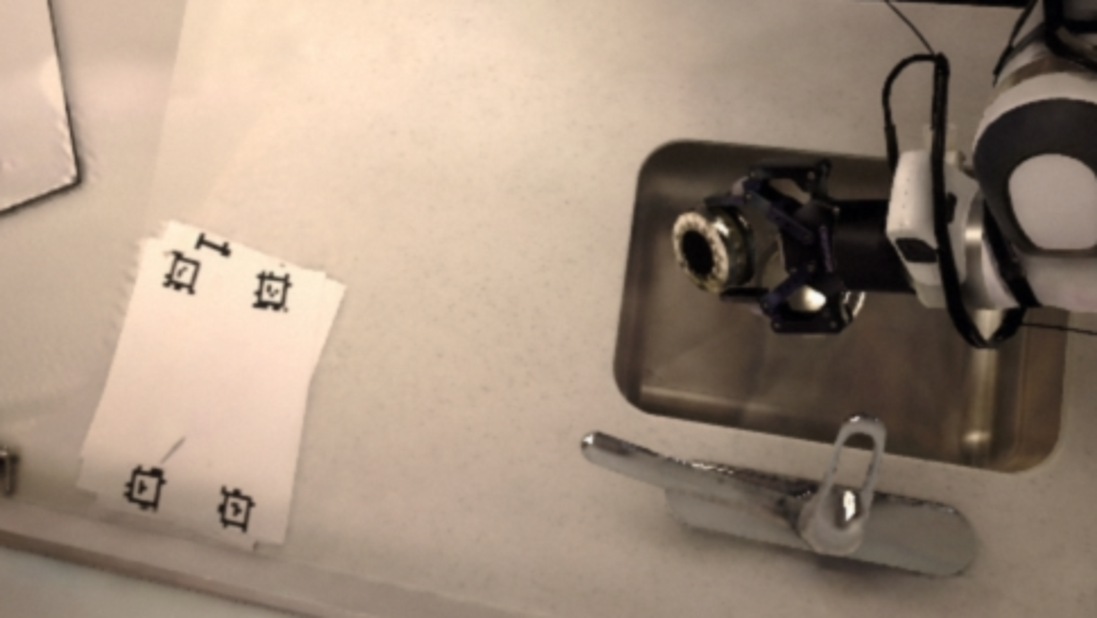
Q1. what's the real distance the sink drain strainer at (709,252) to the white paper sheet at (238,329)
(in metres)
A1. 0.475 m

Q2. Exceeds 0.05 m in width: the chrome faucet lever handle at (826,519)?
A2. no

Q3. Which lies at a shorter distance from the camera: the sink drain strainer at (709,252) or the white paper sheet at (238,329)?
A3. the sink drain strainer

